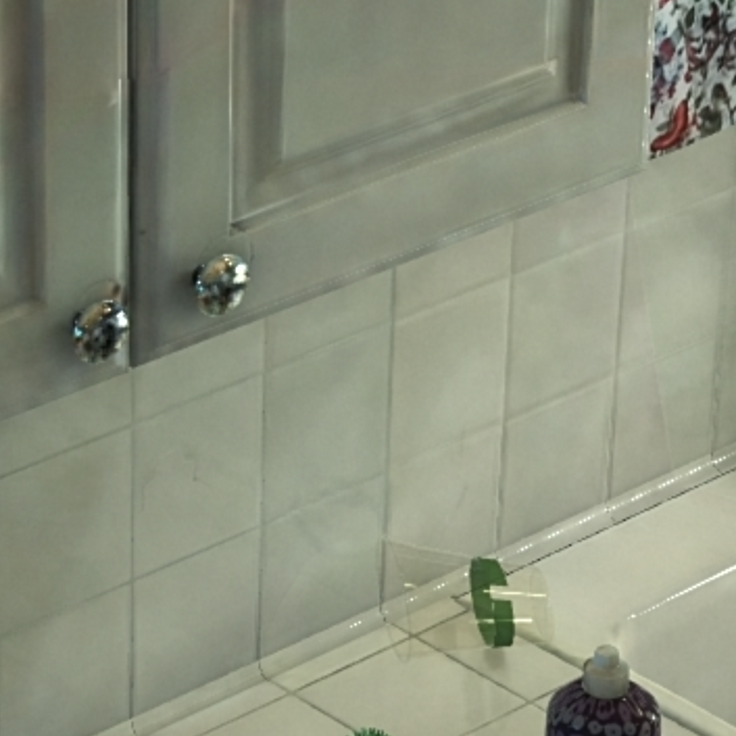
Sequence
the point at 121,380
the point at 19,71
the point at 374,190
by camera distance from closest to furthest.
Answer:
the point at 19,71 → the point at 374,190 → the point at 121,380

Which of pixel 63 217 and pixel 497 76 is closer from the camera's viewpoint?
pixel 63 217

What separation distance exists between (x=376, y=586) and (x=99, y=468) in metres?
0.303

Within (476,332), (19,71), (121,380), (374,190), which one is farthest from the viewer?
(476,332)

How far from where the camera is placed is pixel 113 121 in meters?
2.033

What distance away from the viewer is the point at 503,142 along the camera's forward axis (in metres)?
2.242

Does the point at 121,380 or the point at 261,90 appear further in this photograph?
the point at 121,380

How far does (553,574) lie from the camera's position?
9.480 feet

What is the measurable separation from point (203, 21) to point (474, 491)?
2.811 feet

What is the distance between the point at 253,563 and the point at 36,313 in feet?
2.291

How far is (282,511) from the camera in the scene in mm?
2721

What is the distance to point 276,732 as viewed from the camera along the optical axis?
2701 millimetres

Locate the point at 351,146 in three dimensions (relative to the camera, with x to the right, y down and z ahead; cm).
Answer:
(-0.9, -11.5, 216.6)

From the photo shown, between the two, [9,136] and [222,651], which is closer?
[9,136]

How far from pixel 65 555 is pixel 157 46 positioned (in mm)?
624

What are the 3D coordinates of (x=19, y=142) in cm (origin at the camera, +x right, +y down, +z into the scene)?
(-16.7, -10.8, 200.4)

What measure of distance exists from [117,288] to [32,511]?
1.646 feet

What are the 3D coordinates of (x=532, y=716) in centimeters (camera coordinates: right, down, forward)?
(10.8, 22.8, 272.8)

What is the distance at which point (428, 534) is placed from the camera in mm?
2836

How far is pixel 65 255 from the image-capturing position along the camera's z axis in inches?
80.44

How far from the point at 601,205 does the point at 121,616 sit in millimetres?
456

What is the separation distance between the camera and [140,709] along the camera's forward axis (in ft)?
8.836

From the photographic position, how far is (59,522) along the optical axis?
2.576m
